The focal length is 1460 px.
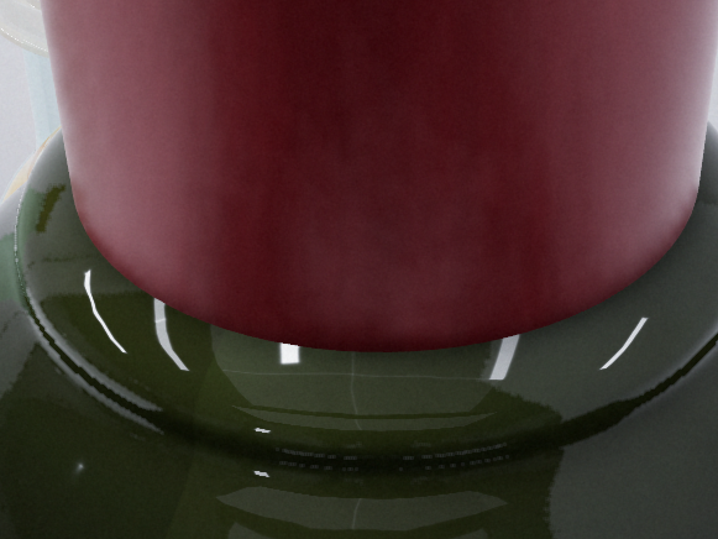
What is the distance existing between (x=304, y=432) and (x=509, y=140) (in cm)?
1.4

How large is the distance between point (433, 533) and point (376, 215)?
13mm

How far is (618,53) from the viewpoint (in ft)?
0.17

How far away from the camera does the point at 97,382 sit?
0.206 feet

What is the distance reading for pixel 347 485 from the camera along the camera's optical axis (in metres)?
0.06

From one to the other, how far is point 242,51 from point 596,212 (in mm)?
16

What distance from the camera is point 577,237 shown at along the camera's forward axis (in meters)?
0.06

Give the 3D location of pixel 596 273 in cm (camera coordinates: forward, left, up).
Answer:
(6.0, -1.0, 0.0)

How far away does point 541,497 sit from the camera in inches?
2.35

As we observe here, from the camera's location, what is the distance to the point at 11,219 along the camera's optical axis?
7.7 centimetres

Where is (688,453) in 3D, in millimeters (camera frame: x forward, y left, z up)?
(62, -14, -8)

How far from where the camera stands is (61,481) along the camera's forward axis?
2.49 inches

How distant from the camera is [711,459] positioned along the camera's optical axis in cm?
6.3

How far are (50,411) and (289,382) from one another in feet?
0.04

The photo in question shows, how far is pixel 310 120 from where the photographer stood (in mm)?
53

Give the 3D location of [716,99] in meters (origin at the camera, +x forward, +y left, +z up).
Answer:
(0.373, -0.092, 0.044)

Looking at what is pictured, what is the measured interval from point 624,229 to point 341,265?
0.01 metres

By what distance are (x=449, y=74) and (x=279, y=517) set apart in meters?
0.02
